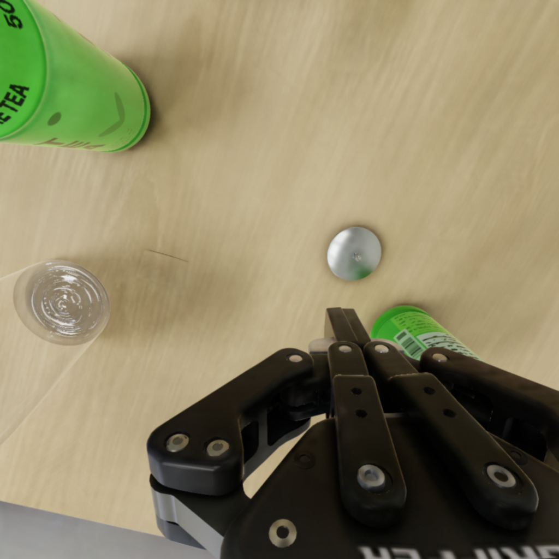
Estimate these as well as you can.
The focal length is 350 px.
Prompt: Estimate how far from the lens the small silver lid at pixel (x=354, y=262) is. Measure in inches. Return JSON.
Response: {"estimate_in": 12.6}

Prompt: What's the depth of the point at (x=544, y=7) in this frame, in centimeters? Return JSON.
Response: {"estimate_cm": 27.7}

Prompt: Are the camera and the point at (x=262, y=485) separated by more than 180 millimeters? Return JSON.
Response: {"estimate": false}

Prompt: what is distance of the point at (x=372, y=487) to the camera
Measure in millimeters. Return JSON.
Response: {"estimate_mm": 66}

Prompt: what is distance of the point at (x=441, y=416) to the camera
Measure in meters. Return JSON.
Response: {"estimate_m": 0.084}

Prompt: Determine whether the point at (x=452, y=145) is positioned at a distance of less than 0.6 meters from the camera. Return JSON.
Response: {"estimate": true}

